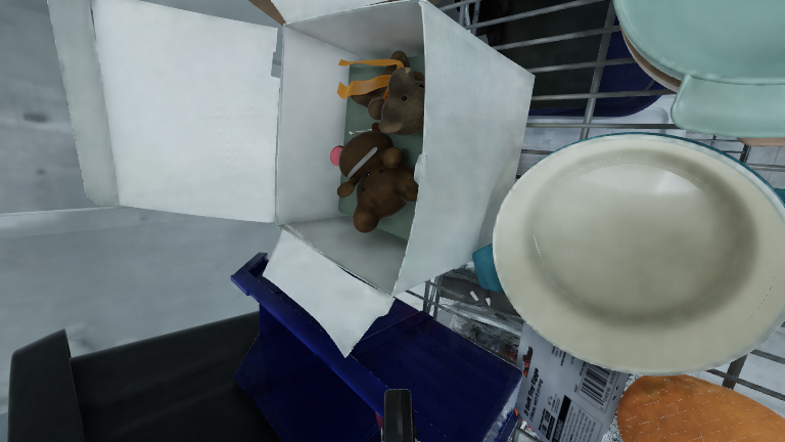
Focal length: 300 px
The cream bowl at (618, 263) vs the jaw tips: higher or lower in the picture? higher
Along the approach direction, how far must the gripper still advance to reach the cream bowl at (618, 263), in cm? 7.2 centimeters
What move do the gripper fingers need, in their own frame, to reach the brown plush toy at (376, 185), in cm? 1.3 centimeters left, 9.8 centimeters up, 7.6 centimeters forward
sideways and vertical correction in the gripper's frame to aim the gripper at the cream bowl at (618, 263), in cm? 15.0 centimeters right, 4.7 centimeters up
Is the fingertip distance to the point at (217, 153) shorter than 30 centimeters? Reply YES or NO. YES
